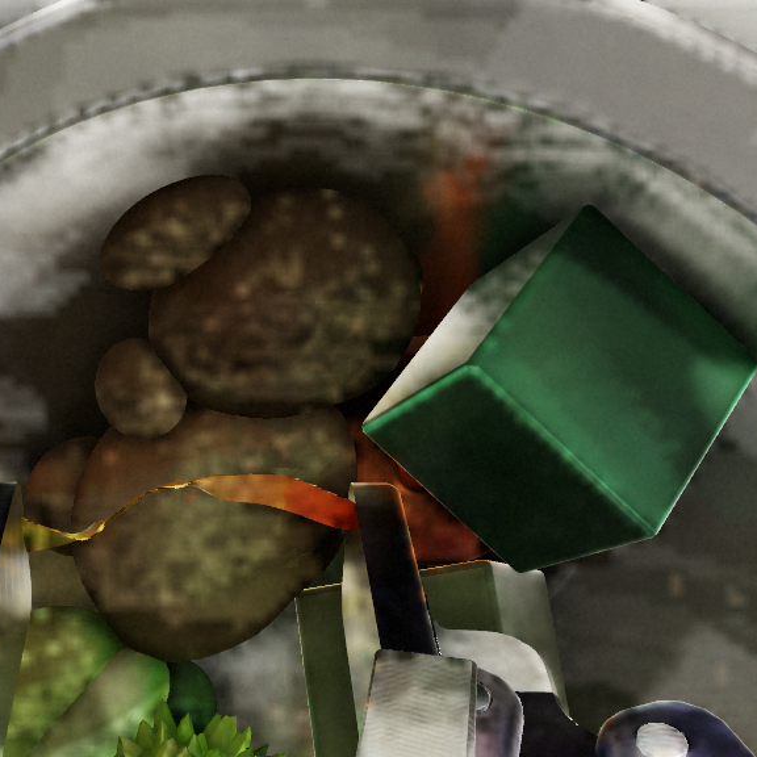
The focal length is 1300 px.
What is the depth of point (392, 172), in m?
0.168
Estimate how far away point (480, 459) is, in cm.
15.7
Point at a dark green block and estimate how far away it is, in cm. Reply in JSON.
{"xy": [569, 417], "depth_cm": 14.7}
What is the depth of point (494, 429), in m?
0.150
